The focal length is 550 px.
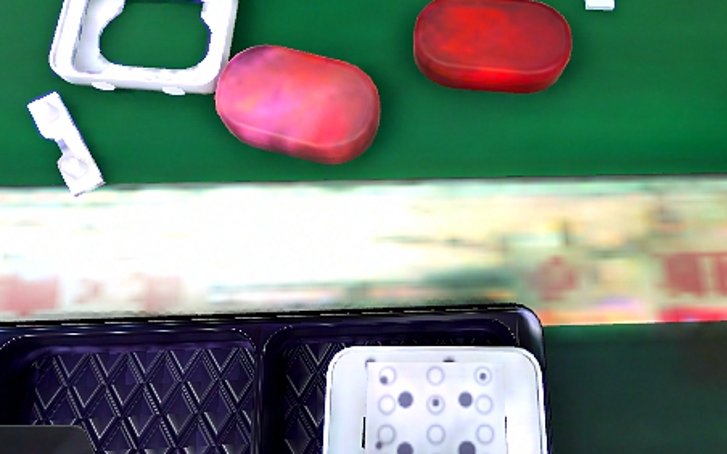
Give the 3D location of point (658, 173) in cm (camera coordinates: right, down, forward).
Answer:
(11.0, -2.0, 19.4)

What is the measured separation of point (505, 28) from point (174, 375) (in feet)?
0.541

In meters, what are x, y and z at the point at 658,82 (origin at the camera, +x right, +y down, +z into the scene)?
(0.115, -0.056, 0.203)

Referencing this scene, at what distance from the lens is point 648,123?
199 mm

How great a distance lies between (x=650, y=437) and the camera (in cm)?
17.1

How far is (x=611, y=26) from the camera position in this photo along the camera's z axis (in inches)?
8.28

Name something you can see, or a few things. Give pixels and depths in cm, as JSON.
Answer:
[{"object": "small white notched bar", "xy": [78, 158], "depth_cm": 20.7}, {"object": "pink rounded block", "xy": [328, 100], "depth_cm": 19.5}]

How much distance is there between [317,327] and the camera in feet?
0.563

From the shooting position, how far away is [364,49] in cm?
21.4

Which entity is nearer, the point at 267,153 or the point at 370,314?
the point at 370,314

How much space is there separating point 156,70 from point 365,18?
0.081 m

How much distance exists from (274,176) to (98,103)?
7.2 cm

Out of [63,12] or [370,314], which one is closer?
[370,314]

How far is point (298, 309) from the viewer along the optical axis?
0.191 m

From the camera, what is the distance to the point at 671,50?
0.676 feet

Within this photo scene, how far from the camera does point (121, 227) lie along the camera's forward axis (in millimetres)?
202

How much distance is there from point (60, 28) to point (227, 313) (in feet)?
0.393
